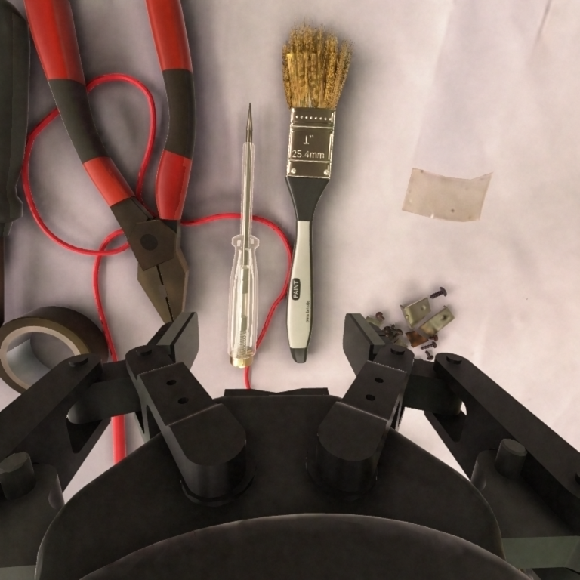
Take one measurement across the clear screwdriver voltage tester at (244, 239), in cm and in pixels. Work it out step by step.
True size ≈ 15.9 cm
Opposite edges: (240, 367), (250, 106)
Size in the image = √((250 − 240)² + (367 − 106)²) = 261 px
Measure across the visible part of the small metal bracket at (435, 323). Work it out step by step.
True size ≈ 2.3 cm
Opposite edges: (425, 332), (450, 311)
Size in the image = √((450 − 425)² + (332 − 311)²) = 33 px
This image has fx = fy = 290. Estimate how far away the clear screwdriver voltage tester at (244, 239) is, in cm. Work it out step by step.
Distance = focal length × true size ÷ size in the image = 290 × 15.9 ÷ 261 = 17.7 cm
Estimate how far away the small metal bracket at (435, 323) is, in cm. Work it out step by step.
Distance = focal length × true size ÷ size in the image = 290 × 2.3 ÷ 33 = 20.2 cm
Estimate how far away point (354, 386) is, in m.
0.080
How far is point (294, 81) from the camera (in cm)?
15.8
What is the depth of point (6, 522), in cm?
5.6
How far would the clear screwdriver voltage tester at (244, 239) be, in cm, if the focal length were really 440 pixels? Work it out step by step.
Distance = focal length × true size ÷ size in the image = 440 × 15.9 ÷ 261 = 26.8 cm
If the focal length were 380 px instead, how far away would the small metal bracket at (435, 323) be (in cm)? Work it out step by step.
Distance = focal length × true size ÷ size in the image = 380 × 2.3 ÷ 33 = 26.5 cm
